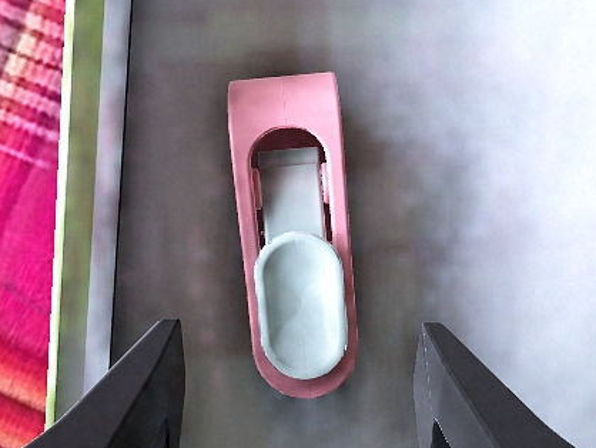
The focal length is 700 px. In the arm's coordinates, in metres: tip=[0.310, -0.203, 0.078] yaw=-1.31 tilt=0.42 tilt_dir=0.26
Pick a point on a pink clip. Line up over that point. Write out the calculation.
Pink clip: pixel (304, 177)
Spot straight below the gripper: (300, 342)
Gap right in the picture: about 0.000 m
Gap up in the picture: about 0.027 m
Picture right, in the arm's axes = (cos(yaw), sin(yaw)) = (cos(-1.31), sin(-1.31)) = (0.258, -0.966)
Picture up, in the arm's axes = (-sin(yaw), cos(yaw)) = (0.966, 0.258)
Move = gap right * picture right + gap up * picture up = 0.000 * (0.258, -0.966) + 0.027 * (0.966, 0.258) = (0.026, 0.007) m
Goal = tip + move = (0.310, -0.203) + (0.026, 0.007) = (0.336, -0.196) m
Length of the move = sqrt(0.026^2 + 0.007^2) = 0.027 m
Lined up to begin with (within 0.02 m)? 0.027 >= 0.02, so no
